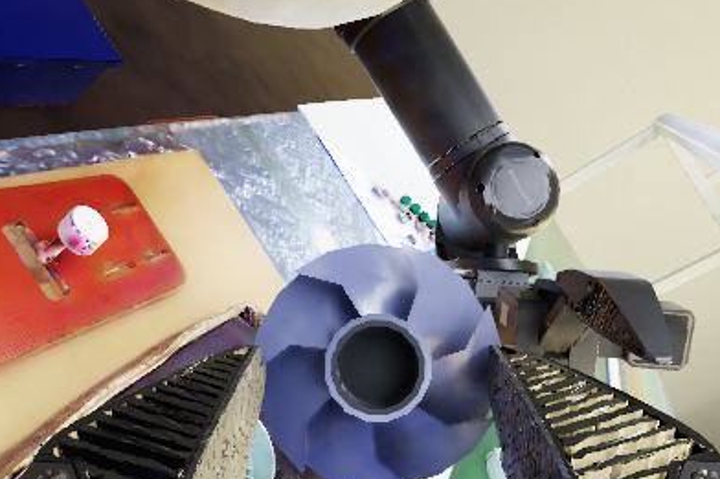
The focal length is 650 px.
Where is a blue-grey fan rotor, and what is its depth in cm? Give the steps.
Location: (381, 334)
Endpoints: (266, 368), (488, 368)
Size in pixels = 488 - 266 = 222 px
True size ≈ 5.1 cm
Depth = focal length × true size / size in pixels = 650 × 5.1 / 222 = 14.9 cm
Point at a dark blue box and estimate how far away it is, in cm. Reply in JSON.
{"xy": [21, 32], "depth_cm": 138.5}
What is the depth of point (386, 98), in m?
0.54
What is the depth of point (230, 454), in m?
0.12
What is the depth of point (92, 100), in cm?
180.0
